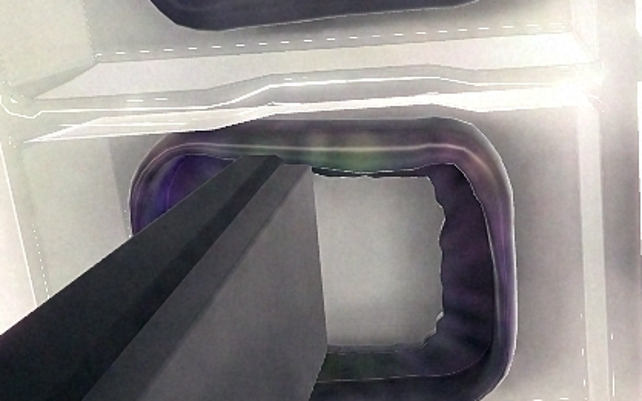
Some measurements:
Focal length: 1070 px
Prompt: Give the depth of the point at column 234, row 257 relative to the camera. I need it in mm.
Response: 79 mm

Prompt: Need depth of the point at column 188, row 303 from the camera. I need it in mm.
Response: 70 mm

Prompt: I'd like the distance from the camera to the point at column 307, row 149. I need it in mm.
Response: 148 mm

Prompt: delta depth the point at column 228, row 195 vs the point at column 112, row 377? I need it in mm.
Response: 33 mm

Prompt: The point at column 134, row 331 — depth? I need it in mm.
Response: 66 mm

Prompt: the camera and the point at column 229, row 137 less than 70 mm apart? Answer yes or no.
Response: no

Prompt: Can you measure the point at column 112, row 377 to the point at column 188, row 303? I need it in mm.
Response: 11 mm

